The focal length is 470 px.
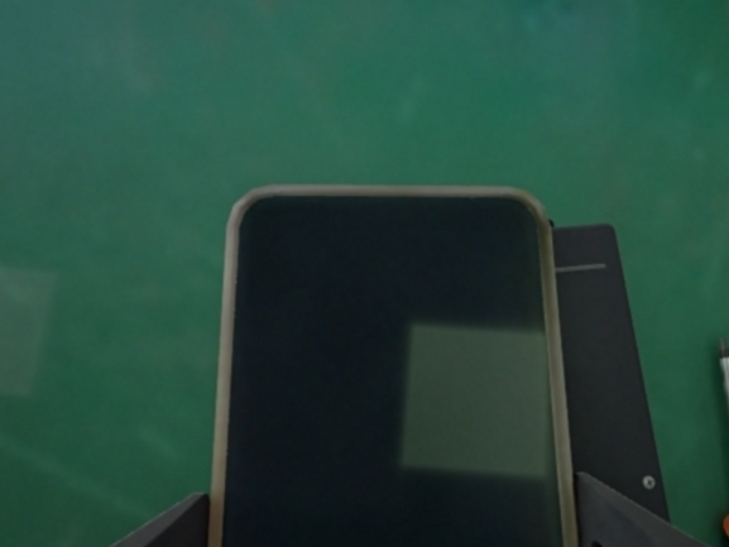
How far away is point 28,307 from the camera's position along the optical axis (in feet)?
0.743

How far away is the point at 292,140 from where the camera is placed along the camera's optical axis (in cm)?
24.1

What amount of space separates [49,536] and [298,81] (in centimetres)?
22.6

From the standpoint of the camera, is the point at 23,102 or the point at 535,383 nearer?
the point at 535,383

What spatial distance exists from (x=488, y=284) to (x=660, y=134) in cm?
18.0

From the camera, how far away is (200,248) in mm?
228

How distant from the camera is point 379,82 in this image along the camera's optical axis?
24.7 cm

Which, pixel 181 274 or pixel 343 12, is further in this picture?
pixel 343 12

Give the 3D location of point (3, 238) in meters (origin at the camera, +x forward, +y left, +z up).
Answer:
(0.238, 0.155, 0.012)

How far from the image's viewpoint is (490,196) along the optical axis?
11.6 cm

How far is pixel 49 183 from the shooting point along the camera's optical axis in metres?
0.244

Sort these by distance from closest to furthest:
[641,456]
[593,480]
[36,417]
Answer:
[593,480] < [641,456] < [36,417]

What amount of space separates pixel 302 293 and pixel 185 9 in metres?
0.215

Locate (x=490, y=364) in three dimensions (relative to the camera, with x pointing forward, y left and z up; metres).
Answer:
(0.103, -0.030, -0.021)

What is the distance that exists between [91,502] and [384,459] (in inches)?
6.25

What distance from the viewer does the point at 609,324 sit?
133mm

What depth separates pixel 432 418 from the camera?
101 mm
